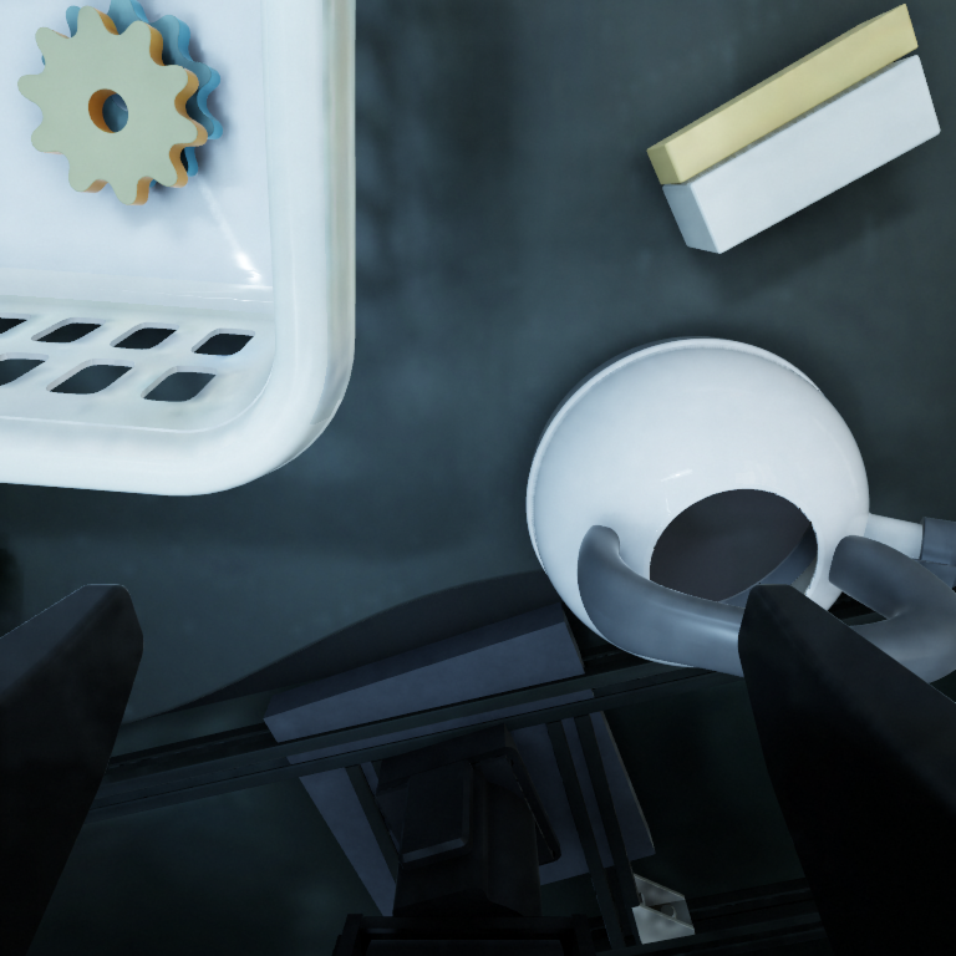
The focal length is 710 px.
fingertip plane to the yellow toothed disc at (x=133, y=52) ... 7.2 inches
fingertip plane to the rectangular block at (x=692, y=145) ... 6.8 inches
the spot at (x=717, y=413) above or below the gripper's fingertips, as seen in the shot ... Above
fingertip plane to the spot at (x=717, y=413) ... 5.3 inches
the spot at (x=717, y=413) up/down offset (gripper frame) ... 1.6 inches down
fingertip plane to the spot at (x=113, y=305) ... 7.3 inches
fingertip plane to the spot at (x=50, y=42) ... 7.2 inches
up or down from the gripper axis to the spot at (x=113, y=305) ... Down
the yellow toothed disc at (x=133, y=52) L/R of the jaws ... Left
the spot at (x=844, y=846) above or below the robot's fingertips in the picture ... Below
